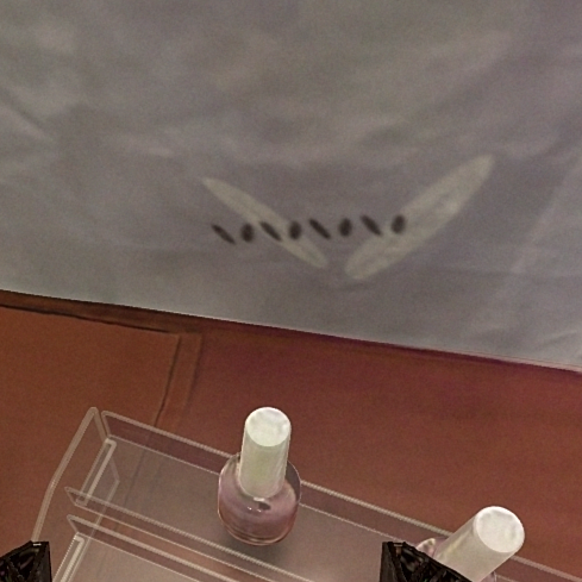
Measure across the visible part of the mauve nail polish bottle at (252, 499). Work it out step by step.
Actual size ~ 3.1 cm
Edge pixels: (217, 493), (298, 507)
Size in the image = sqrt((298 - 217)**2 + (507 - 493)**2) = 82 px
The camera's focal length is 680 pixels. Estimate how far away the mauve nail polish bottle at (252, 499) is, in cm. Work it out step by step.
Depth = focal length * actual size / size in the image = 680 * 3.1 / 82 = 25.7 cm
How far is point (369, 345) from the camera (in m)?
0.404
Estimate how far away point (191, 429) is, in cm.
37.8
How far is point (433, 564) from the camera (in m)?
0.135
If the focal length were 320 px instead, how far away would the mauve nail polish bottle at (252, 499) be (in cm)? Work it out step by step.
Depth = focal length * actual size / size in the image = 320 * 3.1 / 82 = 12.1 cm
